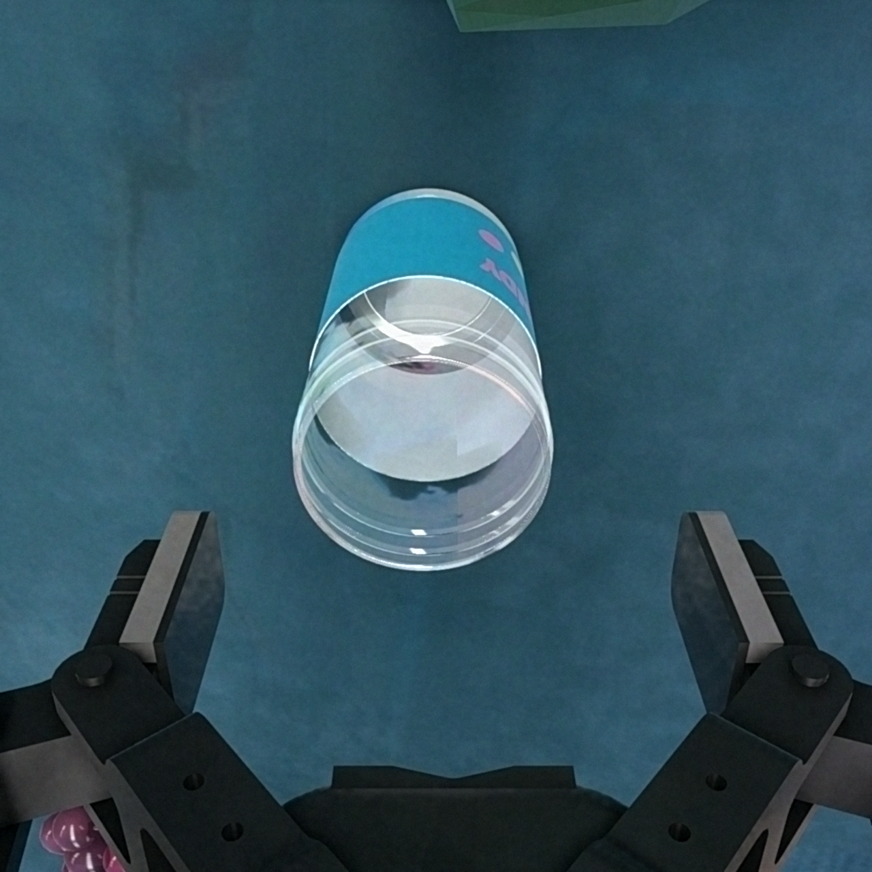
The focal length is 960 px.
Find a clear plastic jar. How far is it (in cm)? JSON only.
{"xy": [375, 415], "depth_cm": 26.0}
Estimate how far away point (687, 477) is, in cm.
32.5
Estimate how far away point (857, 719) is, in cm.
13.5
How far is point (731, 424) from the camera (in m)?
0.314
